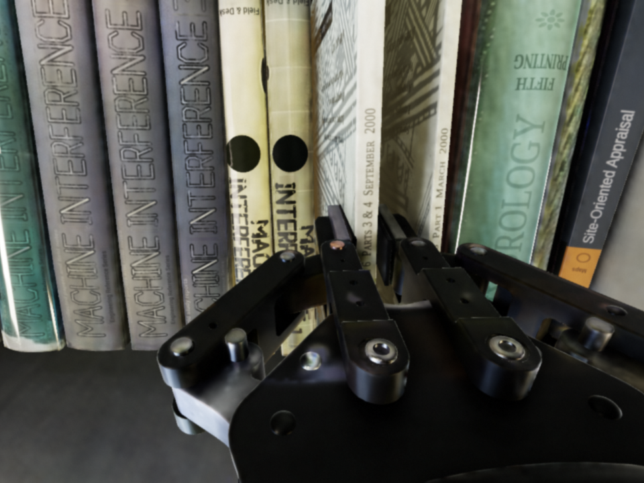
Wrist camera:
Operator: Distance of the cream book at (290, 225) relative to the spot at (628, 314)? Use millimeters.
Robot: 177 millimeters
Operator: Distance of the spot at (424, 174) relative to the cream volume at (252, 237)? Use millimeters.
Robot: 130 millimeters
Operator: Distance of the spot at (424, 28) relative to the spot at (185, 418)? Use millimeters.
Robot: 159 millimeters
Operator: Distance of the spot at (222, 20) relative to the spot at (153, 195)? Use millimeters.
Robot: 116 millimeters
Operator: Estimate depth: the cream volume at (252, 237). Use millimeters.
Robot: 239 millimeters
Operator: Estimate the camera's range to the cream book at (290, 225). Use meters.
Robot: 0.240 meters
